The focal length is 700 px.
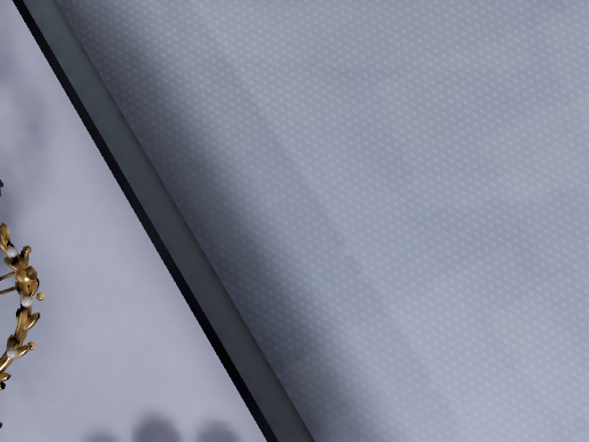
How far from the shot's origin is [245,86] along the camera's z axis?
0.190m

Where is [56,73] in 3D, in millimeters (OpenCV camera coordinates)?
(-50, -31, 148)

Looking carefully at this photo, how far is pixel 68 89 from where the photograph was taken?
14.7 centimetres

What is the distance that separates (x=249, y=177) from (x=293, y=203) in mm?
14

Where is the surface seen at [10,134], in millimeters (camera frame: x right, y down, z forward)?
(-77, -24, 190)

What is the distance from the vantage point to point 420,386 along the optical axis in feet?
0.584

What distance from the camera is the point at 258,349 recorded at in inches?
6.95

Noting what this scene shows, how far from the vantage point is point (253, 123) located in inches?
7.42

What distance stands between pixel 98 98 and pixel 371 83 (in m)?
0.071

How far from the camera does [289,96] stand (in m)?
0.189

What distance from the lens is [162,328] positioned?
181 millimetres

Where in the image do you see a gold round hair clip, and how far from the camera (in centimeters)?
[27, 275], 15.0 centimeters

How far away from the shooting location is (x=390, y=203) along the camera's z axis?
0.183 m

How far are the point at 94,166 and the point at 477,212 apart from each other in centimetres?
10.2

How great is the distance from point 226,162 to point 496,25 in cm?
8.1
